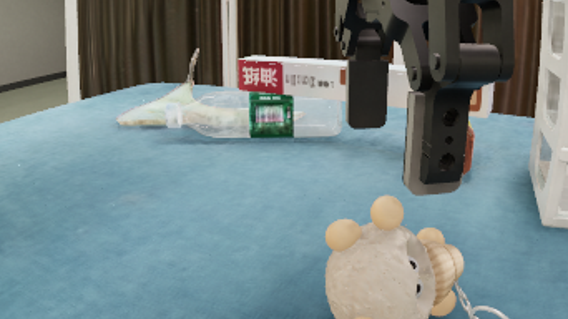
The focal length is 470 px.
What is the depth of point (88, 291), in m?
0.274
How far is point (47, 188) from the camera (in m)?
0.438
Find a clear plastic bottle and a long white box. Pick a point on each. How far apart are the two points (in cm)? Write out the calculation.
Clear plastic bottle: at (225, 120), depth ≈ 57.9 cm
Long white box: at (263, 68), depth ≈ 58.0 cm
Offset across the image ≈ 8.0 cm
Depth offset = 58.0 − 57.9 = 0.1 cm
Straight-line distance = √(offset across the image² + depth offset²) = √(8.0² + 0.1²) = 8.0 cm
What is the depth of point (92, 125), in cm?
67.7
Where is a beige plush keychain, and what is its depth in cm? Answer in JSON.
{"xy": [399, 288], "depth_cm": 20.1}
